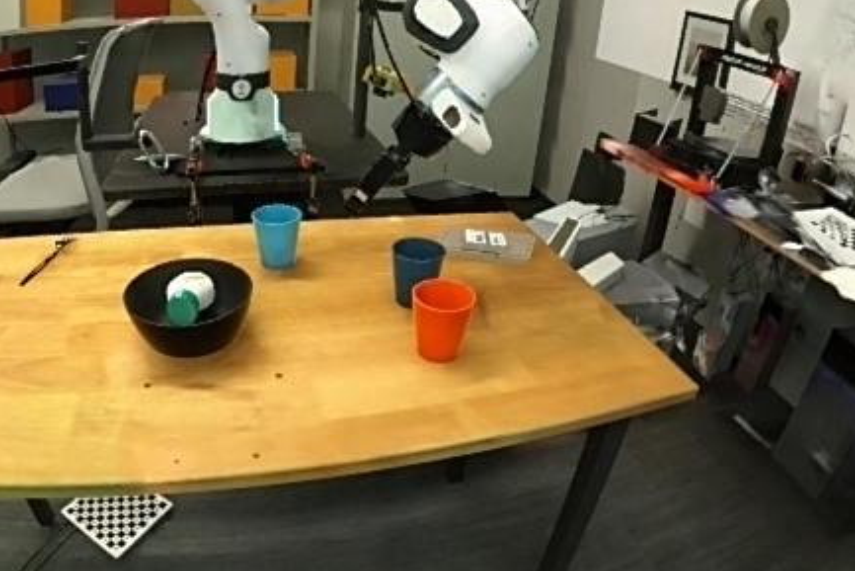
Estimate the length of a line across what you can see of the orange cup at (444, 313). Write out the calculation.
True size ~ 10.7 cm
Opposite edges: (444, 279), (444, 363)
Apparent size = 363 - 279 = 84 px
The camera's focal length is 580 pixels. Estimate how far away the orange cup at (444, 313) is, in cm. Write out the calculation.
Distance from the camera = focal length * true size / apparent size = 580 * 10.7 / 84 = 73.9 cm
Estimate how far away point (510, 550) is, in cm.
125.4
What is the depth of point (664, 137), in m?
1.81
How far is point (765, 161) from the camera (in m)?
1.54
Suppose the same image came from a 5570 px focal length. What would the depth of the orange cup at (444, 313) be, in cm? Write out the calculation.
Distance from the camera = focal length * true size / apparent size = 5570 * 10.7 / 84 = 709.5 cm
